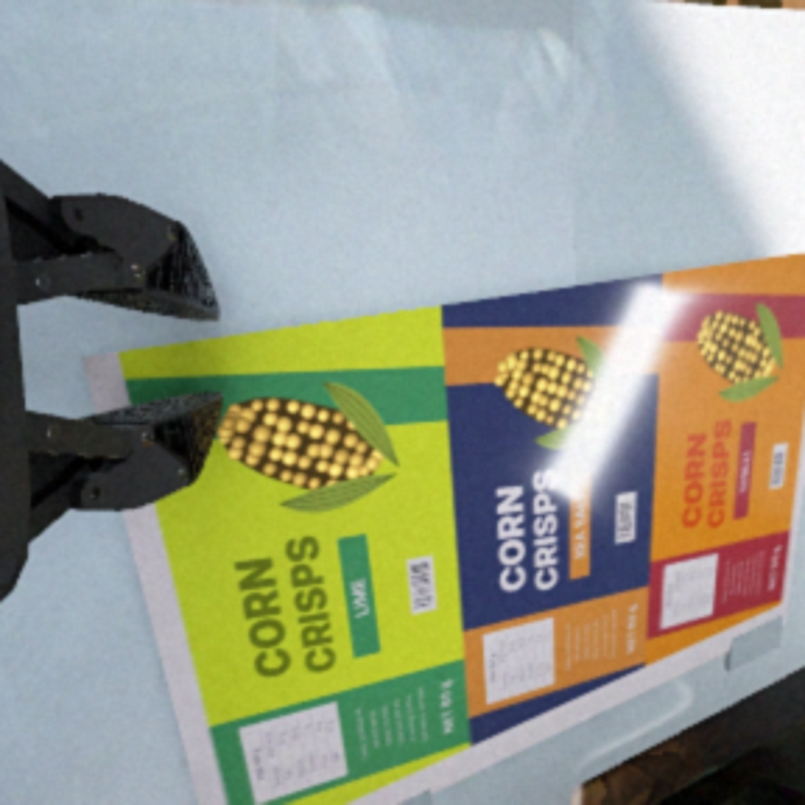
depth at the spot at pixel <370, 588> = 25.6 cm
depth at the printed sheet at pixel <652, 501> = 31.4 cm
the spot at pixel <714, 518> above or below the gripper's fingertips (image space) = below
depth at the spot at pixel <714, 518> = 33.9 cm
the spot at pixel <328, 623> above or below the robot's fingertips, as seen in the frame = below
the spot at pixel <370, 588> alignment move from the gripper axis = right: 6.6 cm, down: 12.8 cm
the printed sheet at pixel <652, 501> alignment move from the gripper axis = right: 24.8 cm, down: 9.9 cm
